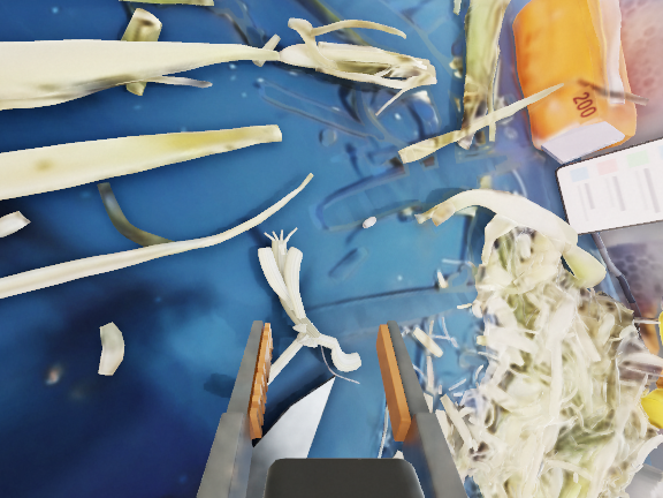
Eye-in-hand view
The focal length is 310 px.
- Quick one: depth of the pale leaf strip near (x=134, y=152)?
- 154 millimetres
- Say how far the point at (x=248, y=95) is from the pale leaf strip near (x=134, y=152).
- 85 millimetres
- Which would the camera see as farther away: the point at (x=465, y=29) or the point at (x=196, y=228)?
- the point at (x=465, y=29)
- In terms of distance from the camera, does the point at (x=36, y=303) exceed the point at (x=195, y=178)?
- no
